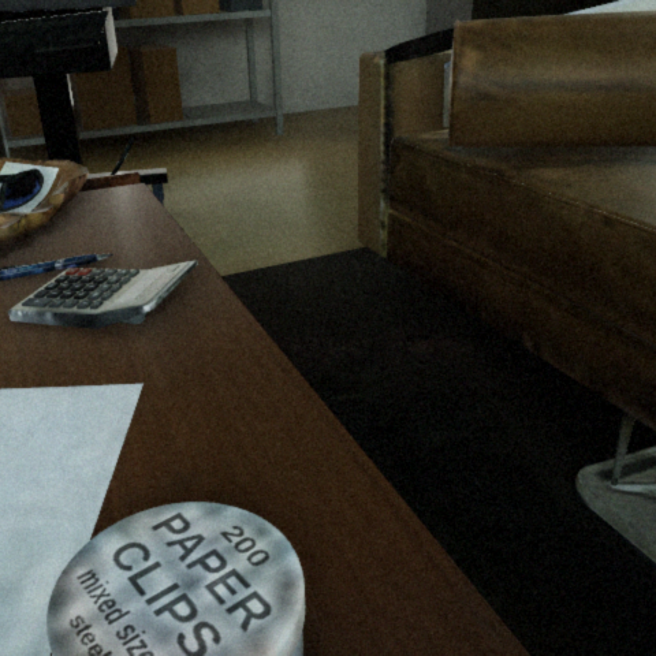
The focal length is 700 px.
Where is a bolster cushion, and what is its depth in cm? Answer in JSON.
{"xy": [615, 85], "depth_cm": 87.0}
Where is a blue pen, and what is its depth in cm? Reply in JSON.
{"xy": [14, 274], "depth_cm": 70.6}
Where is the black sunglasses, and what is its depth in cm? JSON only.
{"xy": [23, 183], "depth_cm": 88.5}
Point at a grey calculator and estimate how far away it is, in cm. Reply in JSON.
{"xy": [140, 294], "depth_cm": 60.4}
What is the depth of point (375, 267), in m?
1.750
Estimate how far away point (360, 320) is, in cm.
149.0
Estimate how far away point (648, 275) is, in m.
0.727
